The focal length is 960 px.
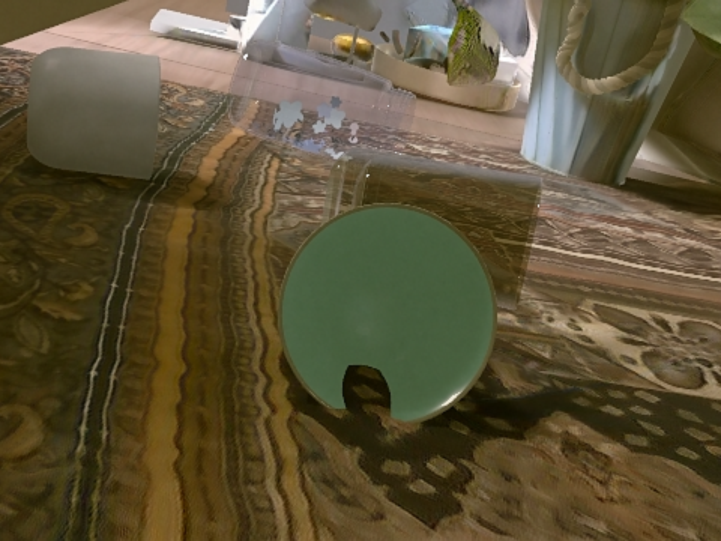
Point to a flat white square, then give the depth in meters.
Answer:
(171, 21), 1.115 meters

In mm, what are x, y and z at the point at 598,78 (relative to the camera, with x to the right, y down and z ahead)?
(203, -163, 810)

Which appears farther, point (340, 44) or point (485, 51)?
point (340, 44)

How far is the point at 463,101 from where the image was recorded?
1.10 metres

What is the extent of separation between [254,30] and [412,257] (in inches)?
29.42

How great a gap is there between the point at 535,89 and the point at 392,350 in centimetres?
52.4

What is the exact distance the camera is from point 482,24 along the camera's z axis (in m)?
0.89

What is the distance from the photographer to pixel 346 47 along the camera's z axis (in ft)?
3.88

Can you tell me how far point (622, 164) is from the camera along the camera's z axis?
85.4cm

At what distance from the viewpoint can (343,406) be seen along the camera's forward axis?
0.35 meters

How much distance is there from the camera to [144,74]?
520 millimetres

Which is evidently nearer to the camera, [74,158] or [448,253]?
[448,253]

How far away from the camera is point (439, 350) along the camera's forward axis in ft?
1.25

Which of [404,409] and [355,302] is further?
[355,302]

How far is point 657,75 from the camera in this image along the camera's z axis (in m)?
0.81

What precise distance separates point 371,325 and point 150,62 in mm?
224

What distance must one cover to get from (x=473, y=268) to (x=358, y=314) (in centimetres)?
5.9

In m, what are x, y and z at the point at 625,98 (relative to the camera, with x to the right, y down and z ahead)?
(0.228, -0.148, 0.816)

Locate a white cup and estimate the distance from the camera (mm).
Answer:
(83, 111), 507 mm
